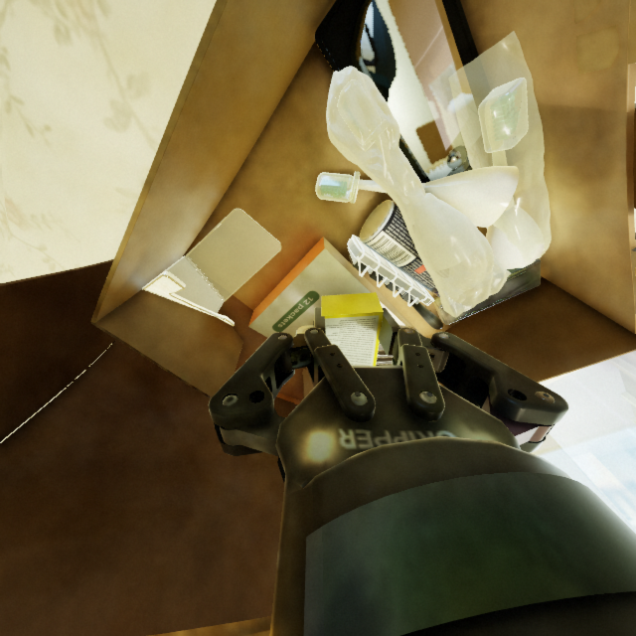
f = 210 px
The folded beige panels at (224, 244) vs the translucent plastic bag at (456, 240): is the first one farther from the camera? yes
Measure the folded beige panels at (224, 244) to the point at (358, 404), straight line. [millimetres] 177 millimetres
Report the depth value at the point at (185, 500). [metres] 0.138 metres
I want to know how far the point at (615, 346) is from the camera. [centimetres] 15.7 centimetres
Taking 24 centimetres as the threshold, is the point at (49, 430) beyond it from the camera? no
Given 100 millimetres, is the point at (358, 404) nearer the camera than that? yes
